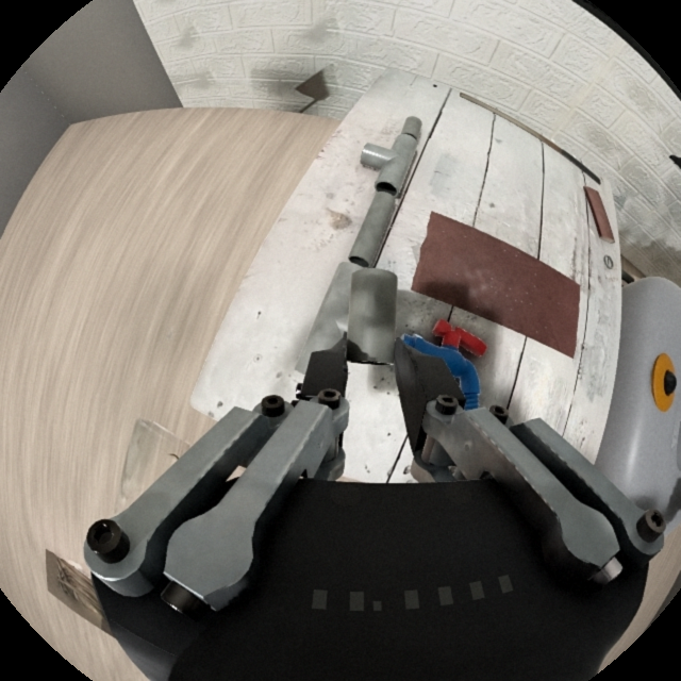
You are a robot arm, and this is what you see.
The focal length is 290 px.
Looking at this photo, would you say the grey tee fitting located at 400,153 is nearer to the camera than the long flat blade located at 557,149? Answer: Yes
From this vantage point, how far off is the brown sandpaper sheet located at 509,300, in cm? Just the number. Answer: 26.0
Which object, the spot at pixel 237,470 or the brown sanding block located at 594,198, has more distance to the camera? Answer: spot at pixel 237,470
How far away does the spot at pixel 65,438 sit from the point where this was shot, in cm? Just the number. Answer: 46.5
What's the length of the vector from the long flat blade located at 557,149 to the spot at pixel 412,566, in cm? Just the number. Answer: 54.9
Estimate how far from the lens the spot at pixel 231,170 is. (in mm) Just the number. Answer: 570
